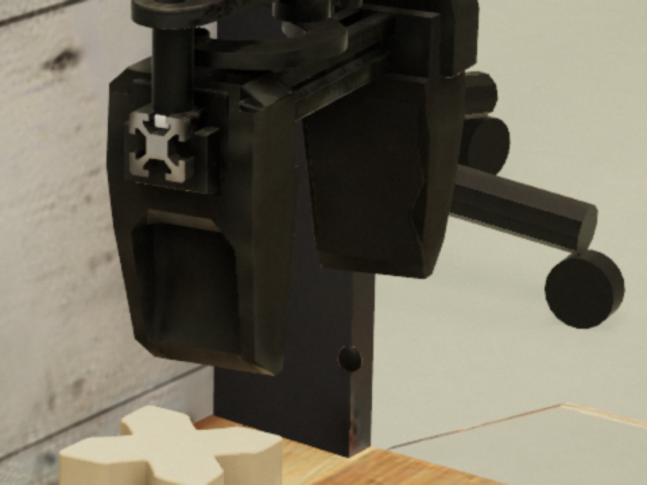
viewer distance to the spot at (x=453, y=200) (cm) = 245
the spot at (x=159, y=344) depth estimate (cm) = 54
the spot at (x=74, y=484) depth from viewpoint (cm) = 49
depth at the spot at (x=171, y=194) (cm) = 52
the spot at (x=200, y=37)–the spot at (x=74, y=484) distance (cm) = 8
